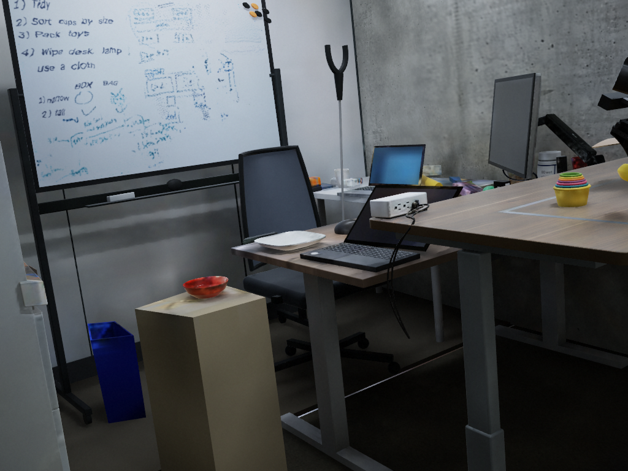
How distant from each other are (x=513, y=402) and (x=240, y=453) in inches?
43.48

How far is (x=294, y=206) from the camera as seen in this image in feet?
10.316

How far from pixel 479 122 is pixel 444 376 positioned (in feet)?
4.140

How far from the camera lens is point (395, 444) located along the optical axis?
234.1 centimetres

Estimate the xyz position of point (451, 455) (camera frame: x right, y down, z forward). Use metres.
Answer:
(0.462, 0.740, 2.233)

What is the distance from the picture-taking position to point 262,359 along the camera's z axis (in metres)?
2.109

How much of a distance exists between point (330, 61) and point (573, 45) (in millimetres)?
1034

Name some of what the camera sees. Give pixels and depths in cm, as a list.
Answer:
- reach grabber (329, 57): 262.2 cm
- square plate (278, 243): 237.1 cm
- red bowl (211, 285): 223.3 cm
- white box (418, 202): 174.3 cm
- large yellow stacking cup (572, 199): 159.4 cm

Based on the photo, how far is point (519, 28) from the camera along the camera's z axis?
2.980m

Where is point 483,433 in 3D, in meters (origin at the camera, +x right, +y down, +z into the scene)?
(0.395, 0.460, 1.548)

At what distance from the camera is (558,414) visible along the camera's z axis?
2434mm

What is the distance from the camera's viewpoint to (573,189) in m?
1.583

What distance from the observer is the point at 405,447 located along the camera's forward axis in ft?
7.605

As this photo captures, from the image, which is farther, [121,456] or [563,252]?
[121,456]

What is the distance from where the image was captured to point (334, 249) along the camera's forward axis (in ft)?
6.986

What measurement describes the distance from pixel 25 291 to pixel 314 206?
151.5cm

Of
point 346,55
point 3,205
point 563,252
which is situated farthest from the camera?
point 346,55

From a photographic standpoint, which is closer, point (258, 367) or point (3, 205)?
point (3, 205)
